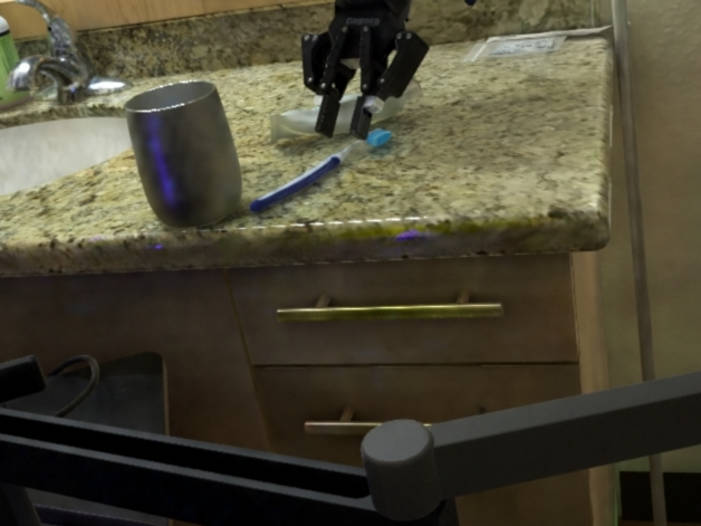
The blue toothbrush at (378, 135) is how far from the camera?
89 cm.
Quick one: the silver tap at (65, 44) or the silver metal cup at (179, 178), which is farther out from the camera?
The silver tap.
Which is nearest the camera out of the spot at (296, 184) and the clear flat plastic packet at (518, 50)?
The spot at (296, 184).
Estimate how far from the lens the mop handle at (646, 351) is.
121 cm.
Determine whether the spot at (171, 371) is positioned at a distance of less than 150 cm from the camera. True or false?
True.
